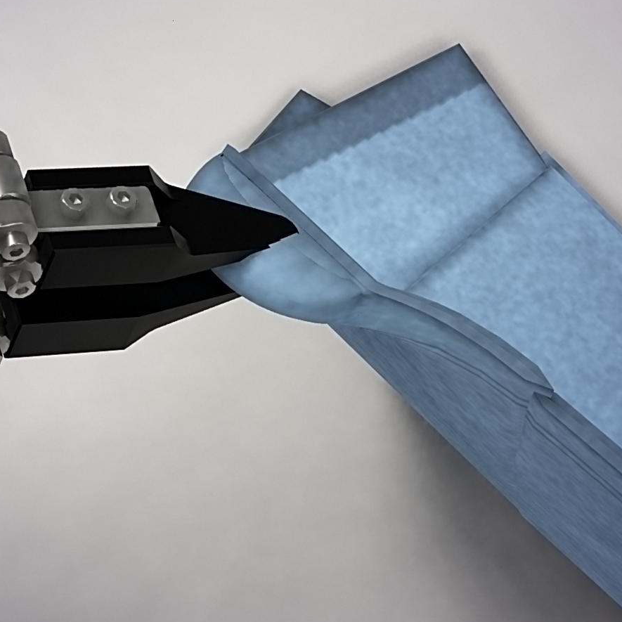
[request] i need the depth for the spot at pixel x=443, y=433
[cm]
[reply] About 66.7 cm
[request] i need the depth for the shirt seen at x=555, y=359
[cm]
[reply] About 76.6 cm
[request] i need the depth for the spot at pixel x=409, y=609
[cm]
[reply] About 76.3 cm
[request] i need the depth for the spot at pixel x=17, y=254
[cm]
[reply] About 47.6 cm
